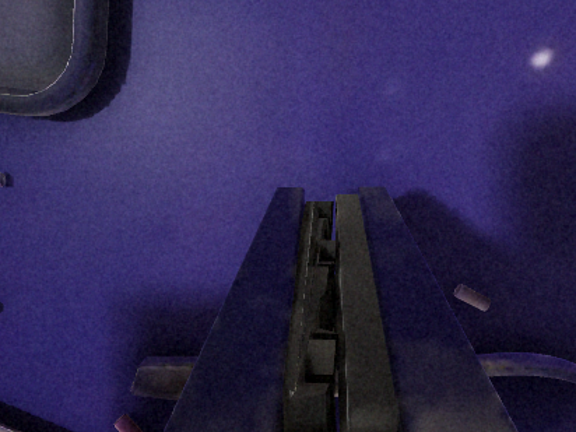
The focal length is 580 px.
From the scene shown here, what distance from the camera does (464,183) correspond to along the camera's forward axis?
0.108 meters

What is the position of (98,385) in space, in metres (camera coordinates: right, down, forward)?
(-0.039, 0.034, 0.119)

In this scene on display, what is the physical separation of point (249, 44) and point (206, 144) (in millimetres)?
20

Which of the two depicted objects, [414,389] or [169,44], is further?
[169,44]

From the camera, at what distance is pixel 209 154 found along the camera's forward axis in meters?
0.110

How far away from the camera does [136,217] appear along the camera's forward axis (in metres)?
0.113

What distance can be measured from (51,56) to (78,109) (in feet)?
0.033

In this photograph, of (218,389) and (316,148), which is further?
(316,148)

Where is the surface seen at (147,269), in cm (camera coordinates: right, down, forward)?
(-2.7, 1.0, 11.5)

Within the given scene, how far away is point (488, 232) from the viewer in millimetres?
109

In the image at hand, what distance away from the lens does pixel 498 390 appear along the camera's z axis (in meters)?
0.113

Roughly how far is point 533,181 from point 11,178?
98 mm

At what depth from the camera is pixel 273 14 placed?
4.18 inches

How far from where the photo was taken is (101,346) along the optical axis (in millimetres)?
118

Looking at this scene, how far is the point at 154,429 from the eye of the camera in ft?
0.392

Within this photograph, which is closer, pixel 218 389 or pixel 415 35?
pixel 218 389

